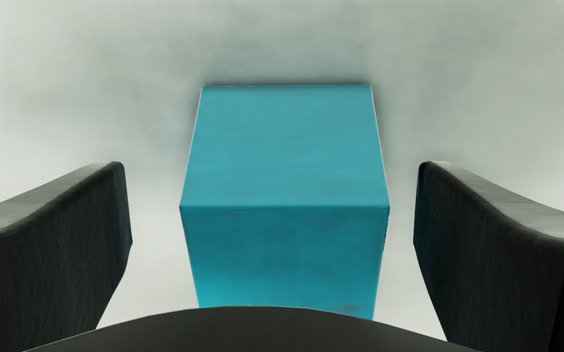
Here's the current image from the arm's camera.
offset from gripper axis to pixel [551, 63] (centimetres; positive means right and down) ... (6, -3)
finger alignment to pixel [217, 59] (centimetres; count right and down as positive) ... (-1, -3)
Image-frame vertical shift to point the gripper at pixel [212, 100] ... up
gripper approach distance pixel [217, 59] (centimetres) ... 1
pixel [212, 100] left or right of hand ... left
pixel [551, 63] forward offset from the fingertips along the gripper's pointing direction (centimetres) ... 1
